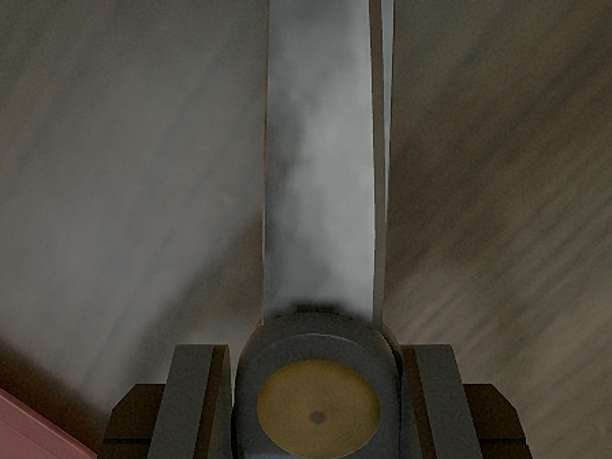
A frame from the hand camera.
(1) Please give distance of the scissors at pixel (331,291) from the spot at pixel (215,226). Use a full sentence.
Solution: Between the scissors at pixel (331,291) and the spot at pixel (215,226), the distance is 66 mm.
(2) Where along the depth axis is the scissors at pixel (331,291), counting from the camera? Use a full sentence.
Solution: The scissors at pixel (331,291) sit 102 mm from the camera.
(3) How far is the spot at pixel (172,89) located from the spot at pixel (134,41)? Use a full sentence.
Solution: The segment joining the spot at pixel (172,89) and the spot at pixel (134,41) has a length of 11 mm.
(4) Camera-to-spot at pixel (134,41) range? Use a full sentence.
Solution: The range from the camera to the spot at pixel (134,41) is 147 mm.
